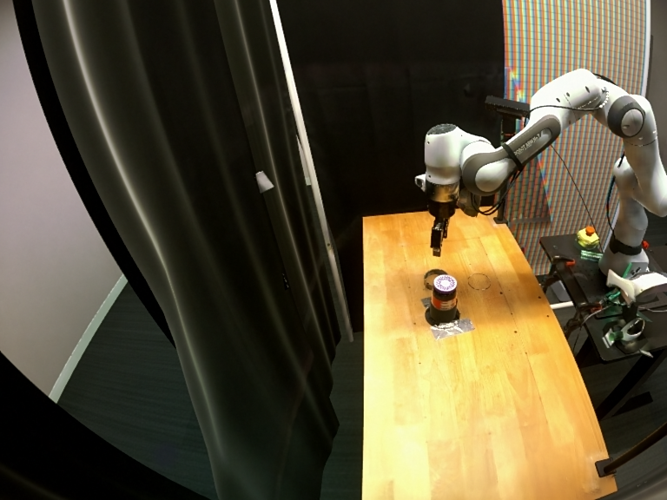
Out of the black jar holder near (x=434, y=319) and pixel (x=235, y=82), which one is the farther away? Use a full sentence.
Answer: Of the black jar holder near (x=434, y=319) and pixel (x=235, y=82), the more distant from the viewpoint is the black jar holder near (x=434, y=319).
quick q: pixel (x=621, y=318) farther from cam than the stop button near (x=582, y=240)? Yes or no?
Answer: No
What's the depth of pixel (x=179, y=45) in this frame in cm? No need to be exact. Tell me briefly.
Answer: The camera sees pixel (x=179, y=45) at a depth of 44 centimeters.
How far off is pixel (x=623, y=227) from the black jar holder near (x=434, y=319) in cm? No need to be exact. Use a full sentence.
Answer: The straight-line distance between the black jar holder near (x=434, y=319) and pixel (x=623, y=227) is 69 centimeters.
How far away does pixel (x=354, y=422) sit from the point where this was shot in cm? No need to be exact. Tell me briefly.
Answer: Looking through the camera, pixel (x=354, y=422) is about 154 centimeters away.
